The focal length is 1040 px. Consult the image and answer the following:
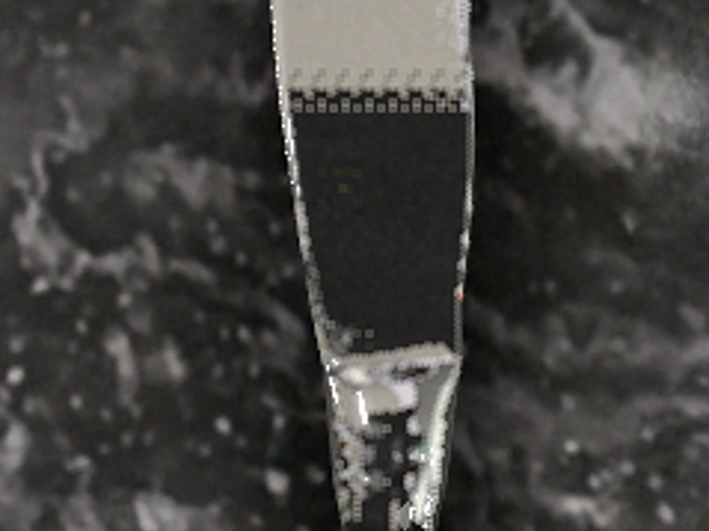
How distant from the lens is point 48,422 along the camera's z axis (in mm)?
125

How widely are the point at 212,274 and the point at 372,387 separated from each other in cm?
2.9

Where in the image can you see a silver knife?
[398,247]

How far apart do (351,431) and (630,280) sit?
4.0cm

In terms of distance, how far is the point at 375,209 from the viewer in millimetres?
107

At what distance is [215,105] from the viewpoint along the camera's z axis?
12.4cm

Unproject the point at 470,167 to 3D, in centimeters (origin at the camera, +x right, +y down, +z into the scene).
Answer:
(1.2, -1.0, 10.6)

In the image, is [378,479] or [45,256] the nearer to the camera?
[378,479]

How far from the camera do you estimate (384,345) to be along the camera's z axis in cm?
10.6

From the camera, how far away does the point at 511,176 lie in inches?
4.78

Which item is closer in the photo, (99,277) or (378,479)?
(378,479)

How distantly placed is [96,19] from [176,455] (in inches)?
2.03

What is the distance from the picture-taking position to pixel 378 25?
0.353 feet

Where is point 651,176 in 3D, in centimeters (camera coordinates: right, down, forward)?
(3.5, -1.0, 12.0)

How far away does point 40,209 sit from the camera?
0.12 m

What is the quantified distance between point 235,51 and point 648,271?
0.06 m

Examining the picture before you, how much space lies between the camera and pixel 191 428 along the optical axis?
0.12 metres
